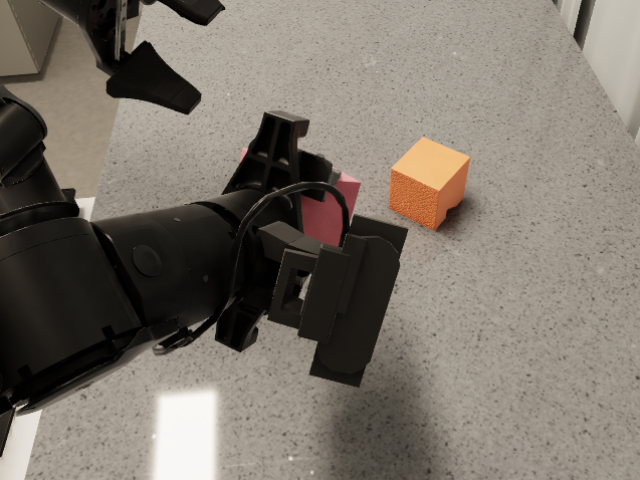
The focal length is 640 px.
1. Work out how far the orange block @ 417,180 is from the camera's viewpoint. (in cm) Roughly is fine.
about 65 centimeters
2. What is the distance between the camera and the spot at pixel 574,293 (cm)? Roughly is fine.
about 62 centimeters
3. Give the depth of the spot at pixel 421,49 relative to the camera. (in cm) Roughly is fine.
about 91 centimeters
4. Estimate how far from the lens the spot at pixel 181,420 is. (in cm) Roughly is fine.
about 55 centimeters
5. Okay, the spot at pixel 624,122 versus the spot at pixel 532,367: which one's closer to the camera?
the spot at pixel 532,367
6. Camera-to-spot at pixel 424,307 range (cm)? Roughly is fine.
about 62 centimeters
